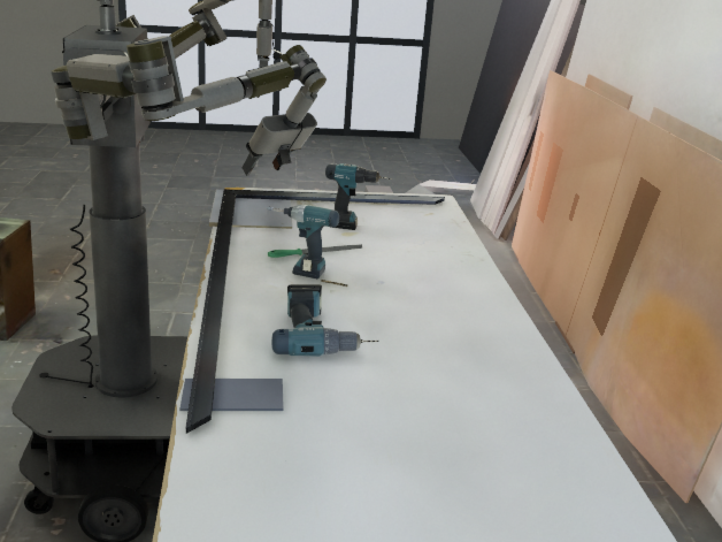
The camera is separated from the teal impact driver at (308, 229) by 2.09m.
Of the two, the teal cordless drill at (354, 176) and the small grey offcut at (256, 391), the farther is the teal cordless drill.
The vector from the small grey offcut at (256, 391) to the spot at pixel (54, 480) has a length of 0.99m.
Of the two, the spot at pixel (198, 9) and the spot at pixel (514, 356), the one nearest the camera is the spot at pixel (514, 356).
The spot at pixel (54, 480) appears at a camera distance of 2.22m.
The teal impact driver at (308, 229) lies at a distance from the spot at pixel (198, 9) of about 0.98m.
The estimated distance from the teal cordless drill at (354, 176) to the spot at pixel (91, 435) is 1.10m.
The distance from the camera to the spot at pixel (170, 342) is 2.66m.
